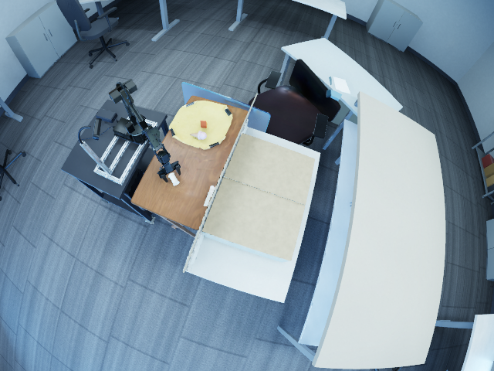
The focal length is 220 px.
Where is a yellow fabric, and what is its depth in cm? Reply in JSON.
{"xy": [215, 113], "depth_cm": 109.7}
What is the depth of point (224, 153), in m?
1.01
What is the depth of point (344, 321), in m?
0.74
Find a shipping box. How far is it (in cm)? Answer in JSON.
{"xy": [249, 212], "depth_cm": 89.9}
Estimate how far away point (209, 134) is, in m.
1.04
